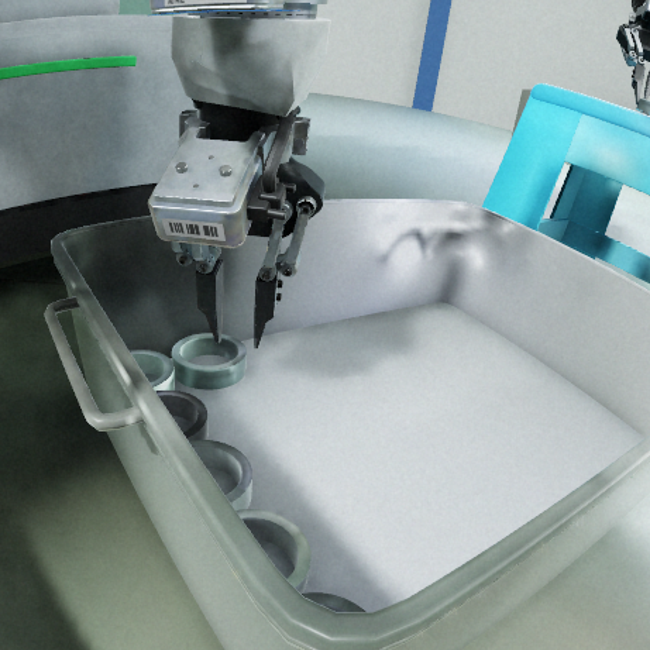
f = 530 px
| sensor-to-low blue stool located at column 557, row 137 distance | 51.3 cm |
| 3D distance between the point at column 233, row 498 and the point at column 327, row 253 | 24.3 cm |
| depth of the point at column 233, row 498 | 24.0 cm |
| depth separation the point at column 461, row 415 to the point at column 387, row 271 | 12.0 cm |
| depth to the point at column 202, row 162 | 22.6 cm |
